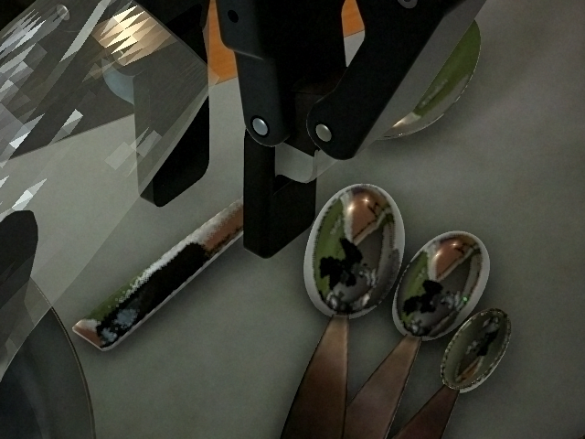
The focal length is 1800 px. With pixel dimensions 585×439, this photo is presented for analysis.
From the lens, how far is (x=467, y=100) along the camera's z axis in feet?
1.772

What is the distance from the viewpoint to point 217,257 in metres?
0.482

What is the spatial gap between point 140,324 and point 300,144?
0.071m

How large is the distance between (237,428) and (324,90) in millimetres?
86

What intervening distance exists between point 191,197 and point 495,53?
0.118 m

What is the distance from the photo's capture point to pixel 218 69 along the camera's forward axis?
1807mm

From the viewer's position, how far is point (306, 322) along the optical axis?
18.26 inches

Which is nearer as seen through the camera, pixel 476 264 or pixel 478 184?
pixel 476 264

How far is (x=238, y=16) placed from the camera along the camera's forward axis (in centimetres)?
39.6

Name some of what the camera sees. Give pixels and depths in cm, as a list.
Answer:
- spoon (172, 271): 46.9 cm
- silver measuring spoons (350, 245): 46.8 cm

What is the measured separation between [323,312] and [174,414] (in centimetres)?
5.1

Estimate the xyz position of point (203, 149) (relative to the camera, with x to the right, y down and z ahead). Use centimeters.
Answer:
(-2.3, -1.8, 46.9)

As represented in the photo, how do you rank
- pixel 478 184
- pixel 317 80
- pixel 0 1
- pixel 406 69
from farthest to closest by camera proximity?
pixel 0 1
pixel 478 184
pixel 317 80
pixel 406 69

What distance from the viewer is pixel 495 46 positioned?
56.2 cm

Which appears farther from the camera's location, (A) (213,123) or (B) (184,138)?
(A) (213,123)

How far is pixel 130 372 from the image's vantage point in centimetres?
44.7

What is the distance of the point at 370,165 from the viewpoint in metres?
0.514

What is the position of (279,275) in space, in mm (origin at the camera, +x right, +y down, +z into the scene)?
(-4, 15, 477)
